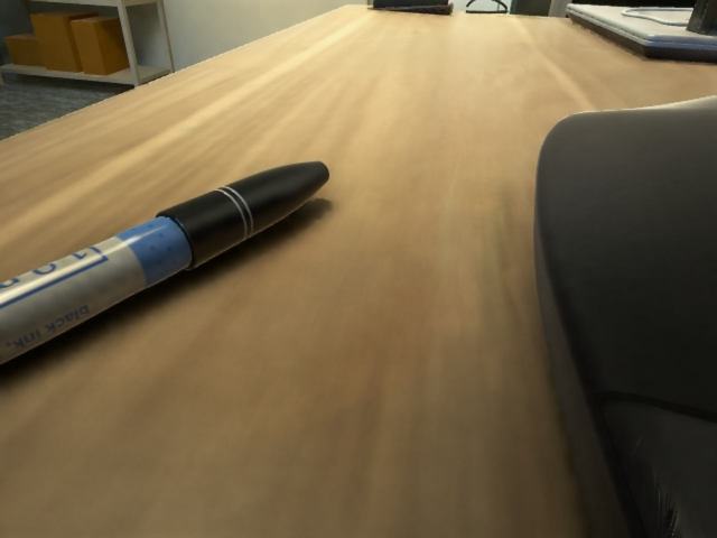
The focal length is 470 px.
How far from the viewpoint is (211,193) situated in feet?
0.349

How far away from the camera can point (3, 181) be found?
13.9cm

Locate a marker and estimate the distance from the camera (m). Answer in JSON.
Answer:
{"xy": [140, 250], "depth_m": 0.091}

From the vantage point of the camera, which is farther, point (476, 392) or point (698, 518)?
point (476, 392)

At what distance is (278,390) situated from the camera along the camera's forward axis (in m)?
0.077

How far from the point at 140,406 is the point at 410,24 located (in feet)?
1.744

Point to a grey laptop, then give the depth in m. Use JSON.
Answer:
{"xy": [698, 45], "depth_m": 0.363}

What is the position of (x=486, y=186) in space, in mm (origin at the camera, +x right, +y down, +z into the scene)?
(41, -26, 151)

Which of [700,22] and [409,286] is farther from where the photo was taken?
[700,22]

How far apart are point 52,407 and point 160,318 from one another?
24 millimetres

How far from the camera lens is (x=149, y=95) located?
22.4 cm

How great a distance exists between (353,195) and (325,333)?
62mm

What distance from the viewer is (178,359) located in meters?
0.082

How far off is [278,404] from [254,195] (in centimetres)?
5.4

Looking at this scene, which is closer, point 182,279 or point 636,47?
point 182,279

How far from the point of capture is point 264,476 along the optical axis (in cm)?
6.5

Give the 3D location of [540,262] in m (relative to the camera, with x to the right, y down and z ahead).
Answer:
(0.037, -0.001, 0.095)

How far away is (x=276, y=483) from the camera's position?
0.064 metres

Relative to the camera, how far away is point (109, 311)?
0.092 meters
